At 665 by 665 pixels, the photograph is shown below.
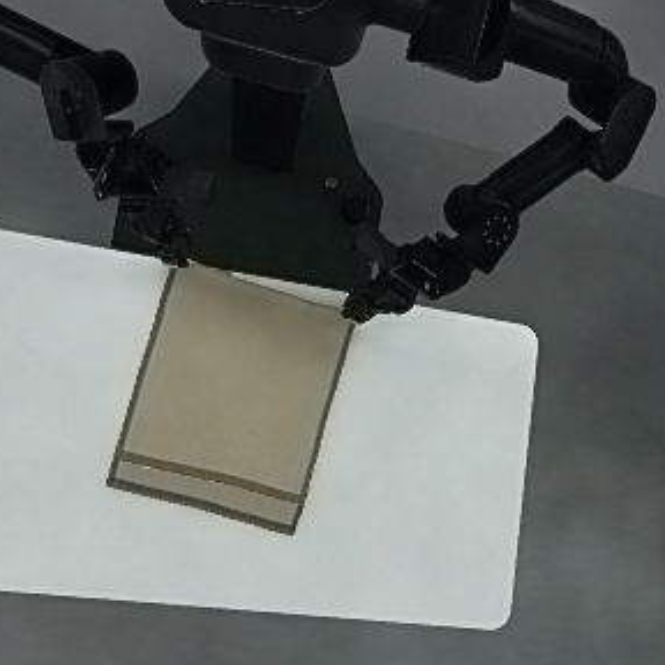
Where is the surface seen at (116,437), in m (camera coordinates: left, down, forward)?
(0.364, 0.185, 1.349)

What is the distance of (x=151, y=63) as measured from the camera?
7.608ft

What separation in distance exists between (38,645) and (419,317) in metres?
1.349

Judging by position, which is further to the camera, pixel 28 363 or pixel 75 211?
pixel 75 211

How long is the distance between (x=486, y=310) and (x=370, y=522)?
3.632 ft

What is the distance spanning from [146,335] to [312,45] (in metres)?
0.586

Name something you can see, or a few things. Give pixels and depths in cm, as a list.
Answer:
- beige towel [202, 442]: 136.0 cm

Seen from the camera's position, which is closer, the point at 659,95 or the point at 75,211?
the point at 75,211

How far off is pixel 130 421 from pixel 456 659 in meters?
1.297

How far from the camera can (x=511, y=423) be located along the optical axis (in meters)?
1.443

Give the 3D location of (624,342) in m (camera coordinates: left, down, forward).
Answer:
(-0.929, 0.031, 2.359)

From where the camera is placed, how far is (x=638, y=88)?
108.6 centimetres

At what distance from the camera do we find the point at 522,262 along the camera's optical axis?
2362mm

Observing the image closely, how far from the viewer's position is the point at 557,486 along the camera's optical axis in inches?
88.21

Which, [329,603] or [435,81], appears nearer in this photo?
[329,603]

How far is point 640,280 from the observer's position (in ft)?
7.893

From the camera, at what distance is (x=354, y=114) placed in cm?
237.5

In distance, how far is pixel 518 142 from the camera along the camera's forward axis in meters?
2.433
